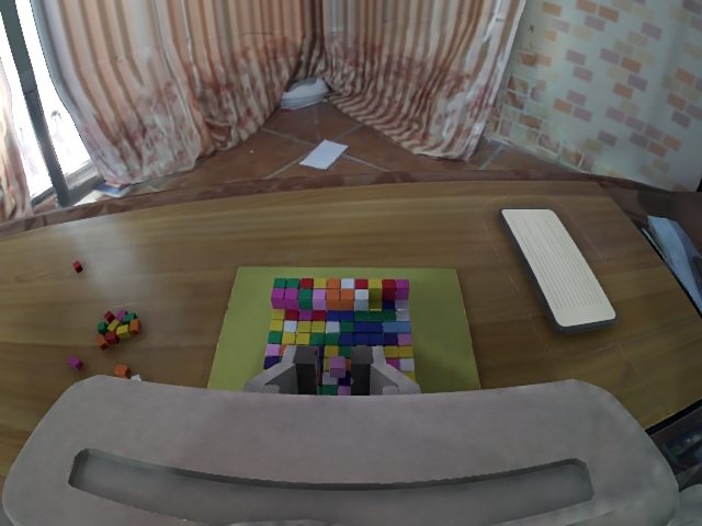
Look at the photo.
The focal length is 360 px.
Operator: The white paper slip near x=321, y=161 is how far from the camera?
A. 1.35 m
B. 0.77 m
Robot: A.
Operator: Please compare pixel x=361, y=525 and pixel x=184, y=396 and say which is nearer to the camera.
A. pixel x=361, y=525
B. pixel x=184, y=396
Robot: A.
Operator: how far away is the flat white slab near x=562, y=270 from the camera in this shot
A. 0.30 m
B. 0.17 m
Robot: A.
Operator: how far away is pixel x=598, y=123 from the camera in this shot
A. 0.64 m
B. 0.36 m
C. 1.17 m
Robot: C.
